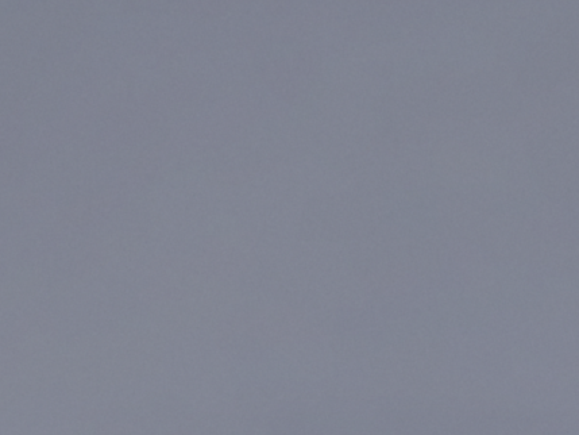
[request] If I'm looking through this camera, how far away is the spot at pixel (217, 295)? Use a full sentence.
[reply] The distance between the lens and the spot at pixel (217, 295) is 128 mm.
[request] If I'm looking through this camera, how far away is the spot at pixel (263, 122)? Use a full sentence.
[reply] The distance between the lens and the spot at pixel (263, 122) is 139 mm.
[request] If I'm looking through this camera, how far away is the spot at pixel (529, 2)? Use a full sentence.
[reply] The distance between the lens and the spot at pixel (529, 2) is 146 mm.
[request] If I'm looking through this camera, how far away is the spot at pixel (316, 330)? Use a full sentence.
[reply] The distance between the lens and the spot at pixel (316, 330) is 126 mm.
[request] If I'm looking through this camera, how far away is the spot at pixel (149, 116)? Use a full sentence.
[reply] The distance between the lens and the spot at pixel (149, 116) is 140 mm.
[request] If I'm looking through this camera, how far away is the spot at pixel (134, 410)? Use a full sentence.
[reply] The distance between the lens and the spot at pixel (134, 410) is 122 mm.
